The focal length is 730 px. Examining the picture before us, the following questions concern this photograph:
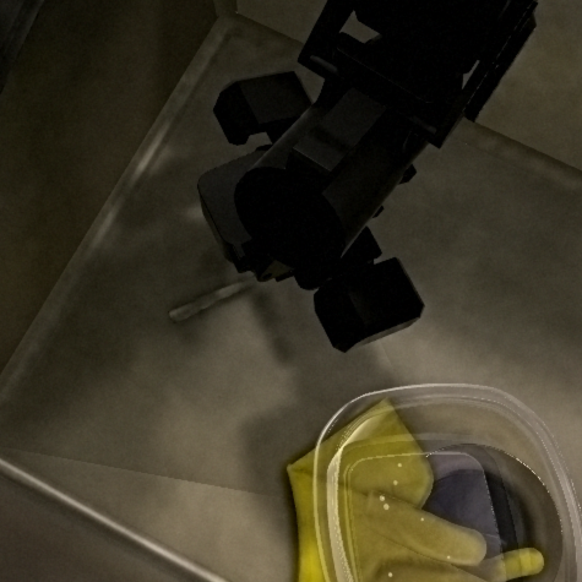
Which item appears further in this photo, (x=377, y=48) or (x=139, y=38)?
(x=139, y=38)

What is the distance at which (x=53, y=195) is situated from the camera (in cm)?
47.6

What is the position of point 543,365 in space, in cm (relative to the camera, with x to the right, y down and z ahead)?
(18.7, 5.6, 54.0)

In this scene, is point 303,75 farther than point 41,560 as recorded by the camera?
Yes

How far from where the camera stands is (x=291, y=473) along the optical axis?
1.682 ft

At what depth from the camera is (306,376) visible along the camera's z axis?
538mm

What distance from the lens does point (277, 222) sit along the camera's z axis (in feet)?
1.076

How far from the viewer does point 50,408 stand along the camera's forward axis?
20.63 inches

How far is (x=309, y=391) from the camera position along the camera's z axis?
1.756 ft

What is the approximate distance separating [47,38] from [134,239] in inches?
7.34

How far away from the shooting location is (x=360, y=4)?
318 mm

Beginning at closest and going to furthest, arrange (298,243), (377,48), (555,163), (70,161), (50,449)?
(298,243), (377,48), (70,161), (50,449), (555,163)

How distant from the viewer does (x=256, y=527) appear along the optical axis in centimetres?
50.8

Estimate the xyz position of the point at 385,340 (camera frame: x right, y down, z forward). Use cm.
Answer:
(7.1, 3.7, 54.6)

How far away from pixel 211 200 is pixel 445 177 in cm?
23.9

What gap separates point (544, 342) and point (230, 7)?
0.357m

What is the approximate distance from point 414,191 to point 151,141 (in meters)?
0.209
